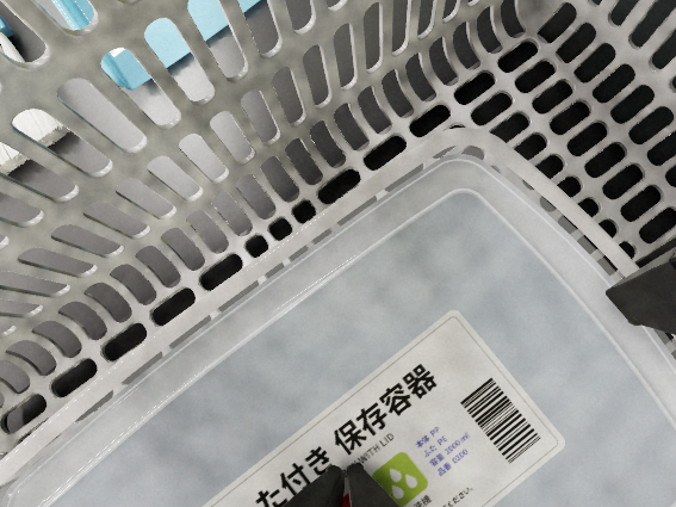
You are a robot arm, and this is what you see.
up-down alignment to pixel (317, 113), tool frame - 101 millimeters up.
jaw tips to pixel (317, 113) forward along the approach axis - 124 millimeters.
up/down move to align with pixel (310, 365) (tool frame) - 26 millimeters up.
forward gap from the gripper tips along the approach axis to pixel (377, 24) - 181 millimeters.
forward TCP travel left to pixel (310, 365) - 19 millimeters.
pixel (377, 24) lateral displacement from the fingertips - 12 millimeters right.
